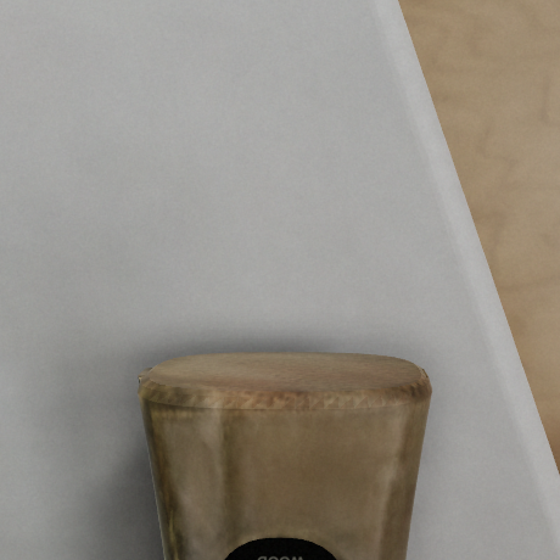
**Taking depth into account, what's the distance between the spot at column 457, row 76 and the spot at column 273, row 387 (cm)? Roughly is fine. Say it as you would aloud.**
Twenty-one centimetres

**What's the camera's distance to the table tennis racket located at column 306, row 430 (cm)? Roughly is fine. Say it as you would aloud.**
Nine centimetres

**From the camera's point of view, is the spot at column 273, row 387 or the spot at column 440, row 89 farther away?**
The spot at column 440, row 89

